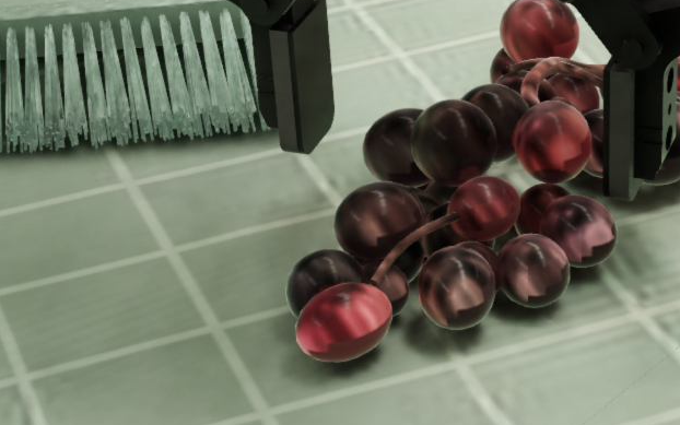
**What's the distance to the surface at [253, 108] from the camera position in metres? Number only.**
0.574

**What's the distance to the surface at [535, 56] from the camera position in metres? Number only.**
0.561

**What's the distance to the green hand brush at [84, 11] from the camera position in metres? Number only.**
0.623

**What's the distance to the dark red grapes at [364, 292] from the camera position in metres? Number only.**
0.474

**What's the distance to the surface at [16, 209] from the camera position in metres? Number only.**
0.552

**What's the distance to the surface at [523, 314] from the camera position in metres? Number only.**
0.494

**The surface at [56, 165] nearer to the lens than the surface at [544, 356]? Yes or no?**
No

